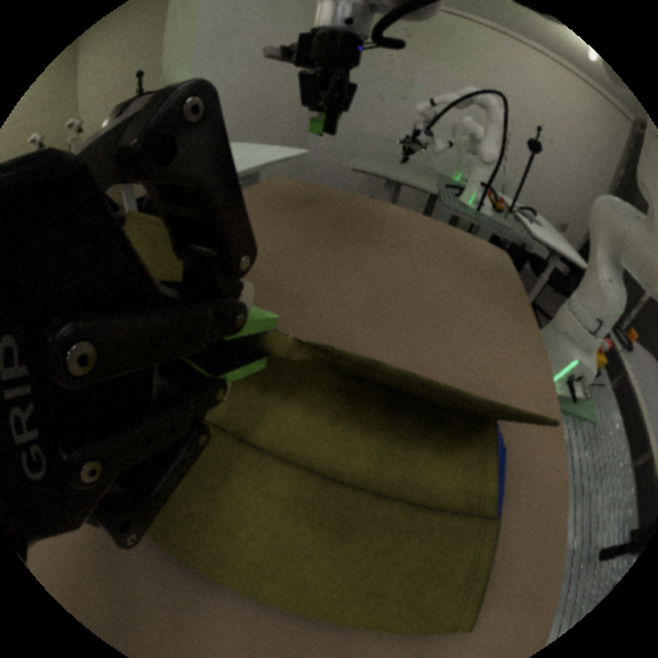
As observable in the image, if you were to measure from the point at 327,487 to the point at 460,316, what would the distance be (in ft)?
0.84

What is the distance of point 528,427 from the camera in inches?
7.95

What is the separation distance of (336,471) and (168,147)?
6.42 inches

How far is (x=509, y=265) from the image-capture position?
453mm

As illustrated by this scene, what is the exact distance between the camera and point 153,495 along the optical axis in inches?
2.39

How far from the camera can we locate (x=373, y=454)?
0.502 feet

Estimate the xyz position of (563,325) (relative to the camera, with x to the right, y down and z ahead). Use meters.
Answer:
(0.453, -0.006, 0.371)

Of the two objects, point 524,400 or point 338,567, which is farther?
point 524,400

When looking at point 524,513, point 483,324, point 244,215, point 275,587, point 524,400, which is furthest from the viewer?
point 483,324

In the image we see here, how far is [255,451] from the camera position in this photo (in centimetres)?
13.9

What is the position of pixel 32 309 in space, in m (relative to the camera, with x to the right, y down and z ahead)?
(-0.043, -0.003, 0.021)

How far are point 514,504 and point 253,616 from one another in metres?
0.21

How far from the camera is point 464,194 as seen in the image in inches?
49.30

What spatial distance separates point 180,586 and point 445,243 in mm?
568

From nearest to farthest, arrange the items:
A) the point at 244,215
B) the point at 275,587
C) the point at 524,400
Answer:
the point at 244,215 → the point at 275,587 → the point at 524,400

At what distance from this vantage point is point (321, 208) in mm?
456

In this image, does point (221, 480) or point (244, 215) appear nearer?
point (244, 215)

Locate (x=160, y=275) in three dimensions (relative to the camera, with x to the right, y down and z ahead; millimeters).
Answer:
(-166, -52, 221)

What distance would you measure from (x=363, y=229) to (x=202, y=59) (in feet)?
5.27

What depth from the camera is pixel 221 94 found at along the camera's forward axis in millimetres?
1126

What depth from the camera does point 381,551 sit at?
0.11 metres

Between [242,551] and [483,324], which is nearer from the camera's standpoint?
[242,551]

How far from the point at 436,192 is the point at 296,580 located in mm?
1657
